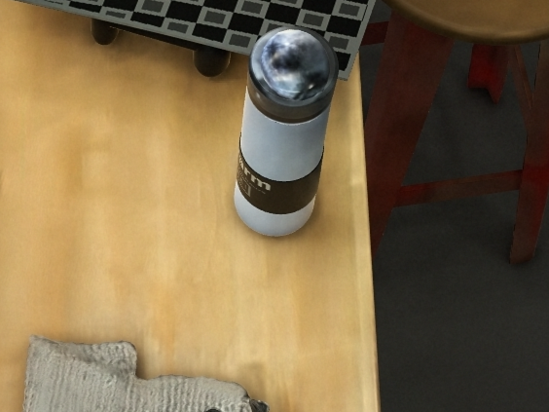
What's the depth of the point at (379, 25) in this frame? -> 3.64 m
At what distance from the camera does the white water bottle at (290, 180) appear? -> 2.56 m
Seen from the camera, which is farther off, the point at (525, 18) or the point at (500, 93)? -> the point at (500, 93)
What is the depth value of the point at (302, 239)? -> 2.67 m
